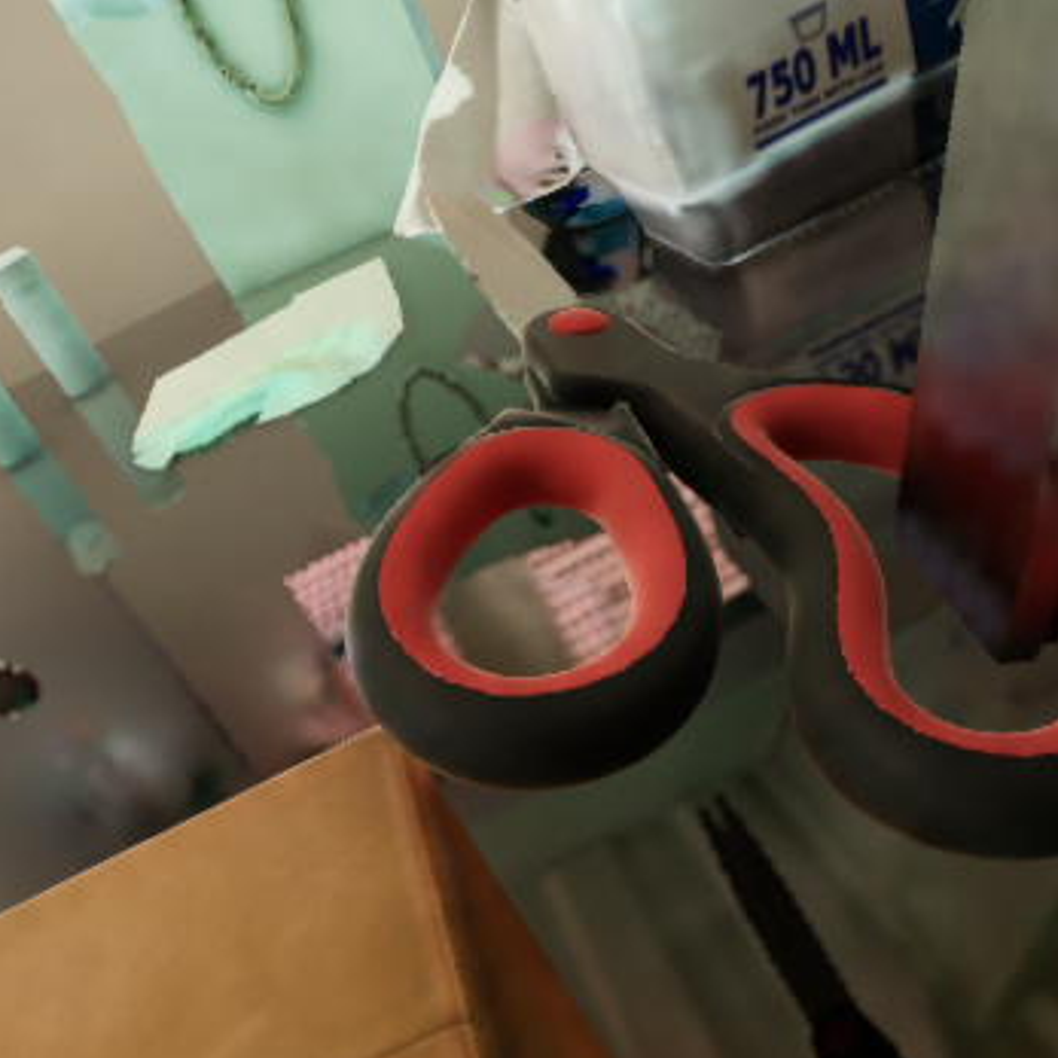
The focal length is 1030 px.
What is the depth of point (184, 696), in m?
0.331
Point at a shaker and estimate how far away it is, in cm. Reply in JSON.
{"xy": [68, 352], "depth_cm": 68.0}
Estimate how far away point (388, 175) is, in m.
0.684
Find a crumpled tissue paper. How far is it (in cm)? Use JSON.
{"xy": [221, 397], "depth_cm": 54.9}
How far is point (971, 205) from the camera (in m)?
0.095
